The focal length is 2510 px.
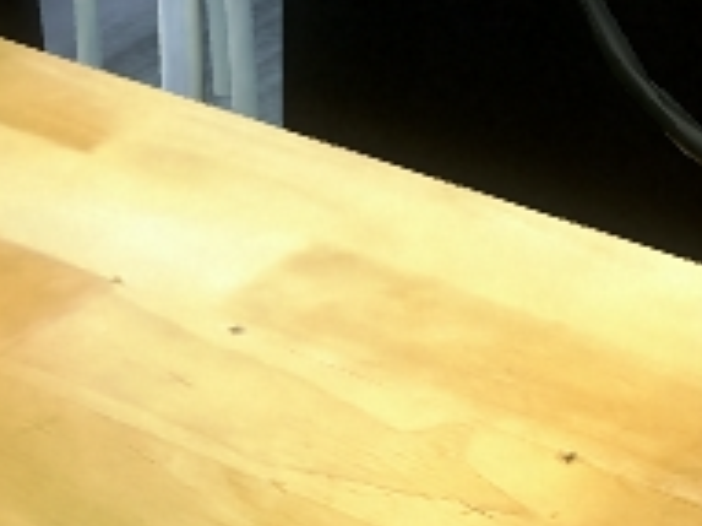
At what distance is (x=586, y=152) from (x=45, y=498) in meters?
0.557

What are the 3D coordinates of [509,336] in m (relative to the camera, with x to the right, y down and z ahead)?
(0.063, 0.029, 0.996)

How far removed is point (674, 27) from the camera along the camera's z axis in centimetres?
131.9

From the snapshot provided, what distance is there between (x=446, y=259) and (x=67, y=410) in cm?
18.1

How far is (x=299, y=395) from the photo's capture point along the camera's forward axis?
0.964m

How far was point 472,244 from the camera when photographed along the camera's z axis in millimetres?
1060

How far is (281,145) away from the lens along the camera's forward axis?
1.144 metres

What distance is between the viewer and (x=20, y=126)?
116.8 cm

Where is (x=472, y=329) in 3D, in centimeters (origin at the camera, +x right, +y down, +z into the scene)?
(4.8, 2.6, 100.1)

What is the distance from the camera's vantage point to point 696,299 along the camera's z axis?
1015 mm

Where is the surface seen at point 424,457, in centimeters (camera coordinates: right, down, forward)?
(2.7, 7.2, 92.5)

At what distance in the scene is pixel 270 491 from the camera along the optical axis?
0.911 m

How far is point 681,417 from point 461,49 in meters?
0.485

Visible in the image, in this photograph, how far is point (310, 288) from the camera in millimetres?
1033

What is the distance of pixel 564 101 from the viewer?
1382 millimetres
